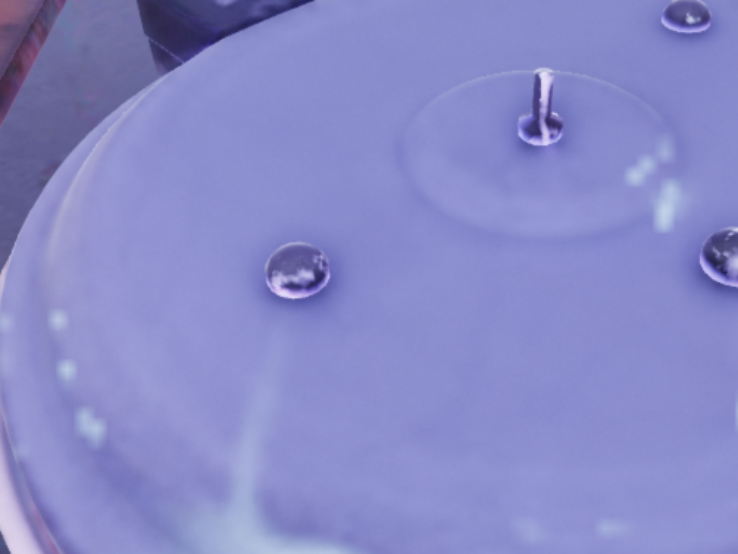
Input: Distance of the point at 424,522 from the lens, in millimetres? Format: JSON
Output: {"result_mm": 231}
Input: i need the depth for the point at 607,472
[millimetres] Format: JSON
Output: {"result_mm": 235}
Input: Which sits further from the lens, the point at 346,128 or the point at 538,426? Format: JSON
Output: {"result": "point at 346,128"}
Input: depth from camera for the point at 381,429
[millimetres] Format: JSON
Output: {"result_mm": 246}
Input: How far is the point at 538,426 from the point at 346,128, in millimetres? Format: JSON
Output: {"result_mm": 136}
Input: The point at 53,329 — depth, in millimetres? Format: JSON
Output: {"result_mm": 301}
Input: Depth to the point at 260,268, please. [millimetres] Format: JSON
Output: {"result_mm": 291}
